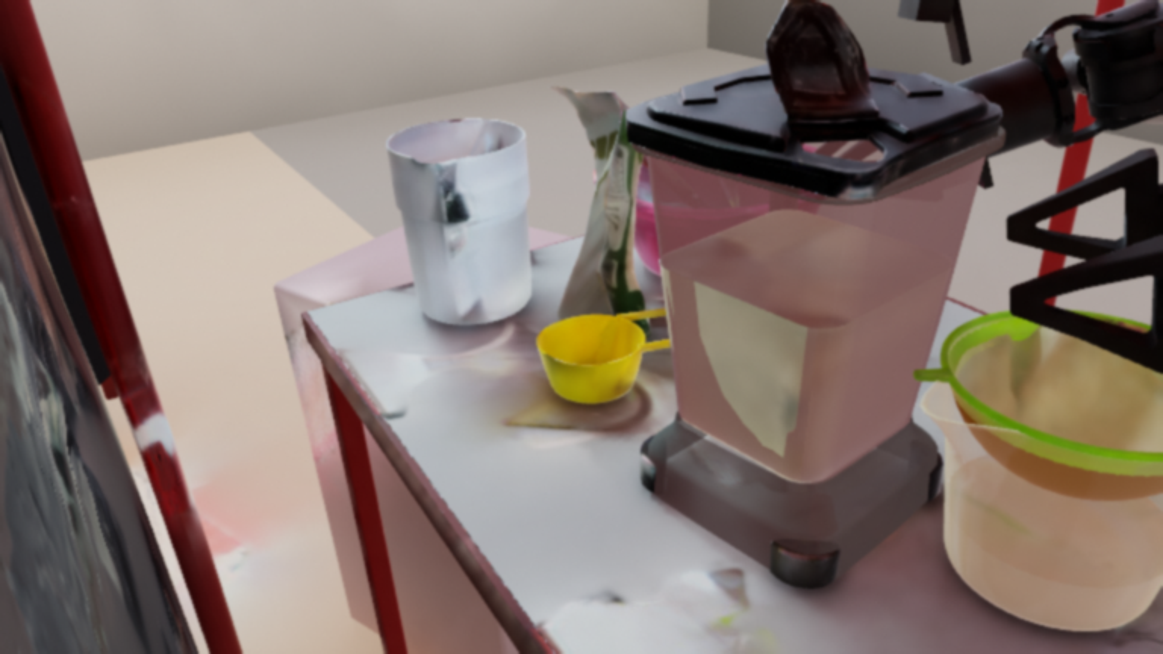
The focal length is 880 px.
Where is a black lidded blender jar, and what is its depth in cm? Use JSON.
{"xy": [779, 309], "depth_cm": 45.2}
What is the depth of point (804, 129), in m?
0.43
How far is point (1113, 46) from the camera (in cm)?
57.4
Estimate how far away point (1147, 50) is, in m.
0.57
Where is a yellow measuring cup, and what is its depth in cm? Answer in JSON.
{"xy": [614, 348], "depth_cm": 72.7}
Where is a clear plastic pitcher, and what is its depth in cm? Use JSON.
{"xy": [1057, 547], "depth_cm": 43.3}
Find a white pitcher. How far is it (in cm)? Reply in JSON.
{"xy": [474, 212], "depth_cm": 74.4}
